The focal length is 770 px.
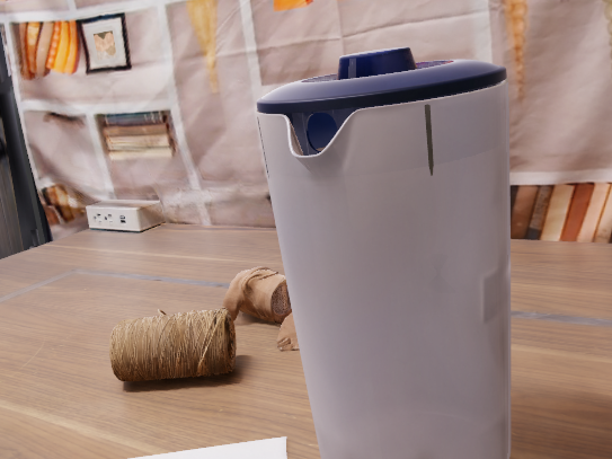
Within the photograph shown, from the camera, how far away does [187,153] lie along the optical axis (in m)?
1.301

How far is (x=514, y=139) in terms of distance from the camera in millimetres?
1033

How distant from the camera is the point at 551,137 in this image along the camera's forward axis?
1.009m

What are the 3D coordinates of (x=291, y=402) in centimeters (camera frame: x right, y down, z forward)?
(-1.3, 15.0, 67.0)

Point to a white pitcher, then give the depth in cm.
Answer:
(416,351), 46.4 cm

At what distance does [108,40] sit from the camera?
1314 mm

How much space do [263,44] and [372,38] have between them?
0.580 ft

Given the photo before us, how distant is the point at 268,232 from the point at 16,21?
0.629 metres

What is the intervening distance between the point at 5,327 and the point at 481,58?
0.706 m

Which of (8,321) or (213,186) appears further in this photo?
(213,186)

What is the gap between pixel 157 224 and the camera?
1.415m

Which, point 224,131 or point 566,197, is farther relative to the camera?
point 224,131

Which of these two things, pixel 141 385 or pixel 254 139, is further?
pixel 254 139

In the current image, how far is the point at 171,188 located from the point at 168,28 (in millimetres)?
287

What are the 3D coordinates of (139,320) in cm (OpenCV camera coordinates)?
(-16.2, 8.9, 74.1)

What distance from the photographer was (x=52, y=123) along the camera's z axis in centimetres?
142.4

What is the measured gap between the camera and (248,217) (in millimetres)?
1311

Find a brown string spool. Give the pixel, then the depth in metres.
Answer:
[157,353], 0.713 metres

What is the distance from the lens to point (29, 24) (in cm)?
138.7
